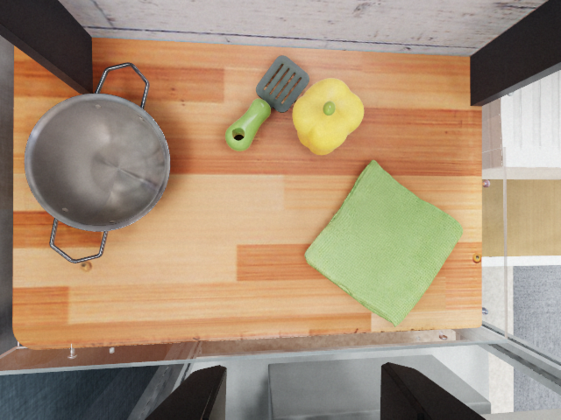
How much should the hand move up or down, in its own frame, to line up with the green cloth at column 379, row 222?
A: down by 5.0cm B: up by 5.0cm
Answer: B: up by 5.0cm
Compute the distance between the fingertips and the wok at column 87, row 153.
A: 35.9cm B: 23.9cm C: 53.9cm D: 15.9cm
Answer: B: 23.9cm
Is the TCP nearer the yellow pepper at column 333, row 119 or the surface at column 171, row 168?
A: the yellow pepper at column 333, row 119 B: the surface at column 171, row 168
Answer: A: the yellow pepper at column 333, row 119
Would the gripper still be short of the green cloth at column 379, row 222 after advancing 6cm in the direction it points?
A: Yes B: No
Answer: A: Yes
How far must the end effector travel sideways and vertically to aim directly at the surface at column 334, row 227?
A: right by 3.8cm and up by 4.7cm B: left by 3.8cm and down by 4.7cm C: left by 3.8cm and up by 4.7cm D: right by 3.8cm and down by 4.7cm
Answer: A: right by 3.8cm and up by 4.7cm
